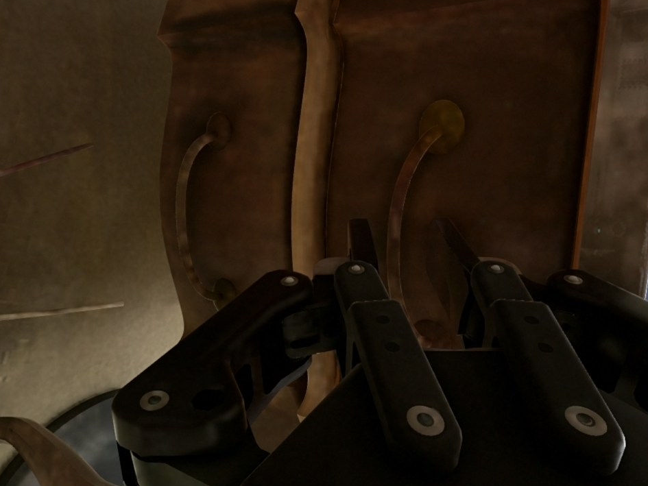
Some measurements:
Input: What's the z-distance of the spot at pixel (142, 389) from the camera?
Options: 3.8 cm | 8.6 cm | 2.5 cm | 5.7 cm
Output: 8.6 cm
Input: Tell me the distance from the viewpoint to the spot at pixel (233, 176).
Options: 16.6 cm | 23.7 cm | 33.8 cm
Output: 23.7 cm
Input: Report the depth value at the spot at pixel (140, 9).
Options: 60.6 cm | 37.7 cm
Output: 60.6 cm
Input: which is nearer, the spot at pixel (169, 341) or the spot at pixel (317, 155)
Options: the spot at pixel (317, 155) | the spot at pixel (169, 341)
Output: the spot at pixel (317, 155)
